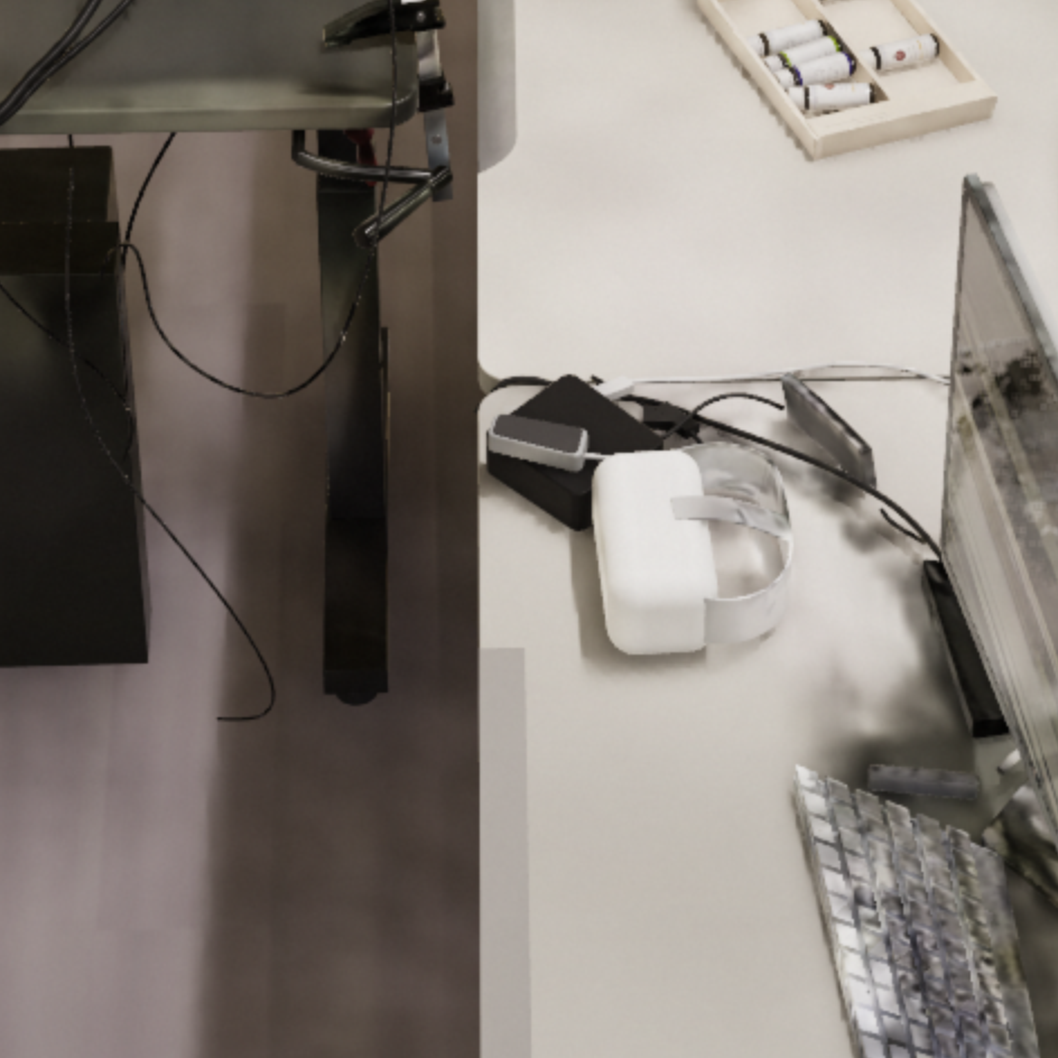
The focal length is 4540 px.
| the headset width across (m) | 0.16 |
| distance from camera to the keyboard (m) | 3.23 |
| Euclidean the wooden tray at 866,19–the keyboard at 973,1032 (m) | 1.35 |
